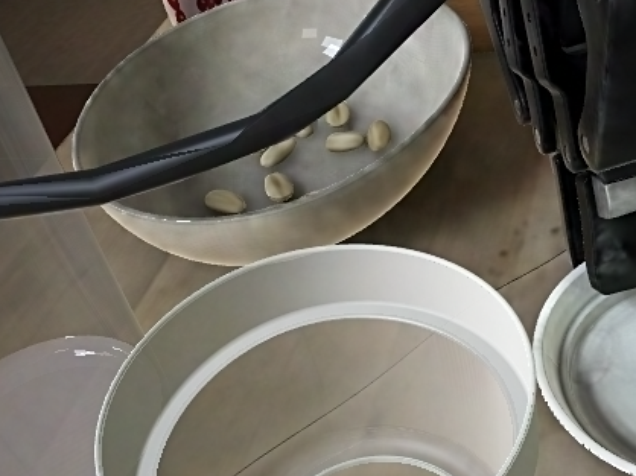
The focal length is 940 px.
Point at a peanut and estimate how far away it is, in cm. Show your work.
Pixel: (219, 199)
Opposite edges: (205, 201), (244, 201)
Size in the image = 244 - 205 = 39 px
True size ≈ 1.5 cm
Distance = focal length · true size / size in the image = 940 · 1.5 / 39 = 36.2 cm
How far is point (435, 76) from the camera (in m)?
0.366
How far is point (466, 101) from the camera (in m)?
0.403
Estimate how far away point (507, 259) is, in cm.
32.3
